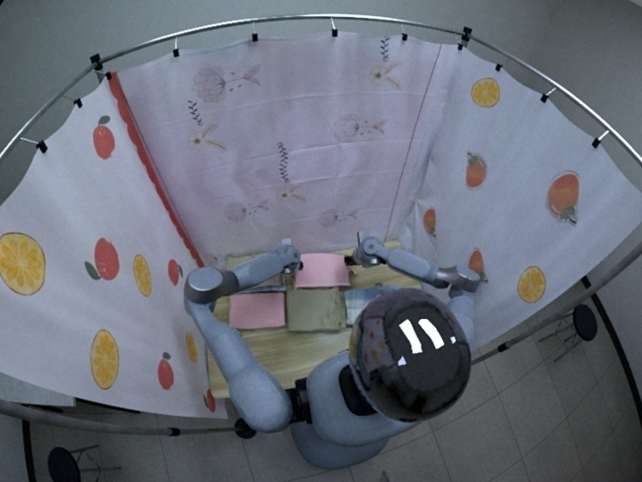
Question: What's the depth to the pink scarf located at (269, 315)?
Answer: 1.14 m

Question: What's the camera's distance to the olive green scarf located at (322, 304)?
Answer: 1.16 m

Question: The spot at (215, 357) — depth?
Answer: 0.55 m

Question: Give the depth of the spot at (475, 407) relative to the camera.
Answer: 1.50 m

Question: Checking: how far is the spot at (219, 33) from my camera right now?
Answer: 1.38 m

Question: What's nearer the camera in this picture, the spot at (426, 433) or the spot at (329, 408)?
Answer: the spot at (329, 408)

